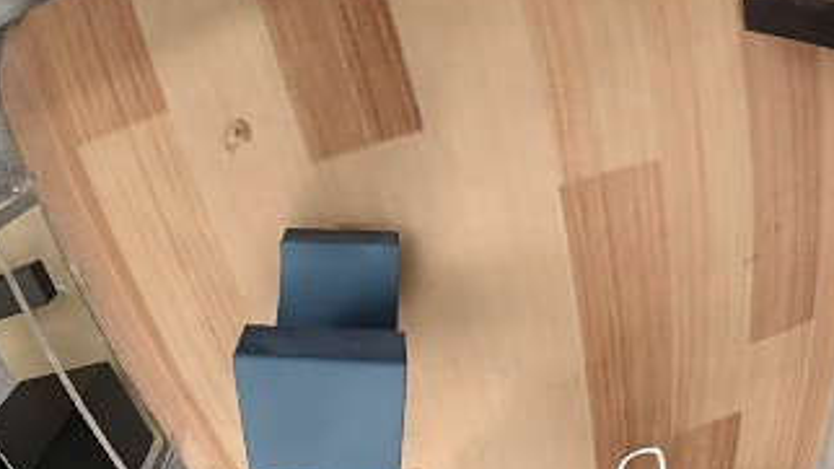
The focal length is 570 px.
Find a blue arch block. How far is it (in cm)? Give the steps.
Pixel: (306, 405)
Edge pixels: (233, 356), (405, 356)
Apparent size = 405 - 233 = 172 px
Actual size: about 2.9 cm
Depth = focal length * actual size / apparent size = 570 * 2.9 / 172 = 9.6 cm
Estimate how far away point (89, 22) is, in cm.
12.4
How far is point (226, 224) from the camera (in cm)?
14.8
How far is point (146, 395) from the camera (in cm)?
17.0
